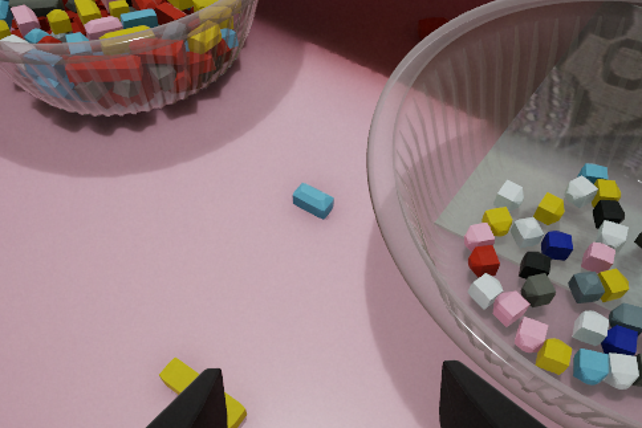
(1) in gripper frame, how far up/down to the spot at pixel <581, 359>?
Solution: down 3.8 centimeters
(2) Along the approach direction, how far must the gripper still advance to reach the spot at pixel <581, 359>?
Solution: approx. 5.5 centimeters
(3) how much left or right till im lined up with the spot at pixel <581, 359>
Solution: right 7.9 centimeters
